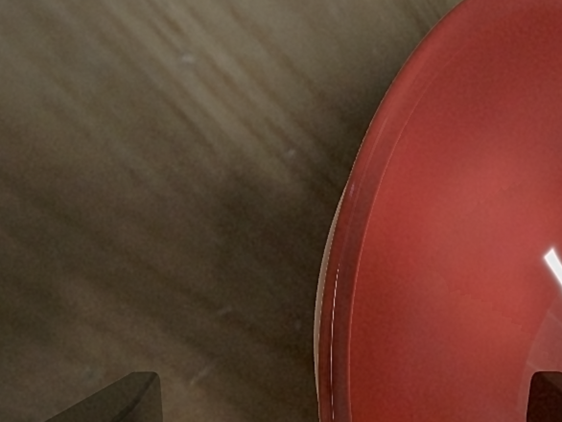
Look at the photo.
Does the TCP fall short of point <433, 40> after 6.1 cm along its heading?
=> No
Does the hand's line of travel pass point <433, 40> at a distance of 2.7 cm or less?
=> No
